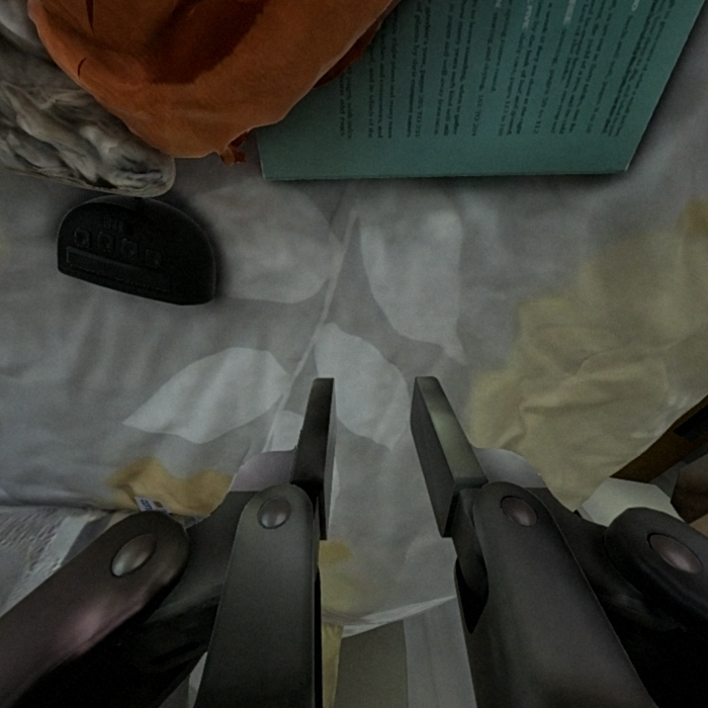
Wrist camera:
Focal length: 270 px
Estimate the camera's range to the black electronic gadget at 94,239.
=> 17.7 cm or so.
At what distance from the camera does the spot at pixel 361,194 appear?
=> Approximately 18.5 cm.
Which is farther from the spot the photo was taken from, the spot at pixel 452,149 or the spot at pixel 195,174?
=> The spot at pixel 195,174.
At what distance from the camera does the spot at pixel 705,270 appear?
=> Roughly 20.6 cm from the viewpoint.
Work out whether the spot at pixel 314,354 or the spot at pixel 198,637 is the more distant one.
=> That would be the spot at pixel 314,354.
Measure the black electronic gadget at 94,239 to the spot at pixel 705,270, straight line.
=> It comes to 45.2 cm.
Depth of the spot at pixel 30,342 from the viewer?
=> 25.2 cm.
